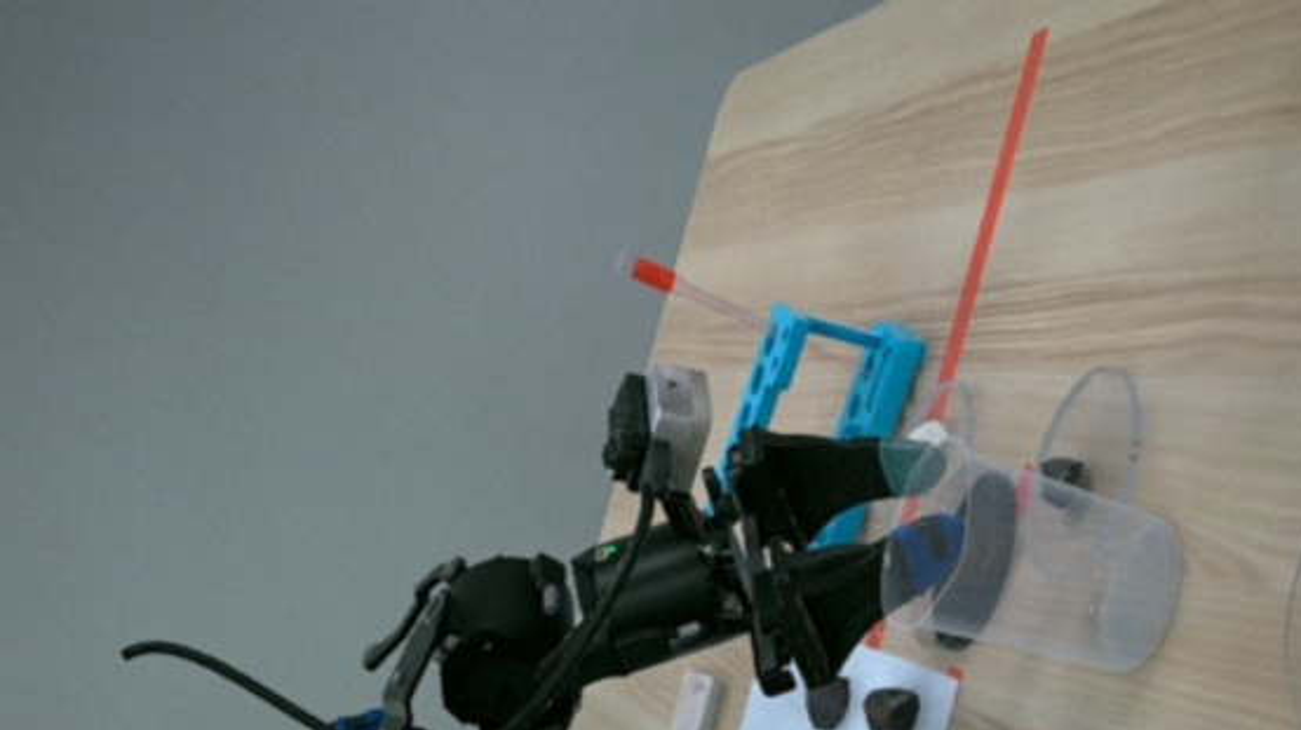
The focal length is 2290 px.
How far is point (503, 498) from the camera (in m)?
2.619
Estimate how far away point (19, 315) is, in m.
2.412
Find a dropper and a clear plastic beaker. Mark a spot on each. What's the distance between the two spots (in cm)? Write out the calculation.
Dropper: at (639, 271), depth ≈ 118.3 cm
Clear plastic beaker: at (1111, 585), depth ≈ 84.5 cm
Difference in the image plane ≈ 23.6 cm
Depth difference = 118.3 - 84.5 = 33.8 cm
Straight-line distance = √(difference in the image plane² + depth difference²) = √(23.6² + 33.8²) = 41.2 cm
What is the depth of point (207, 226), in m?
2.305
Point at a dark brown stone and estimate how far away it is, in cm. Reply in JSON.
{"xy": [881, 719], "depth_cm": 105.8}
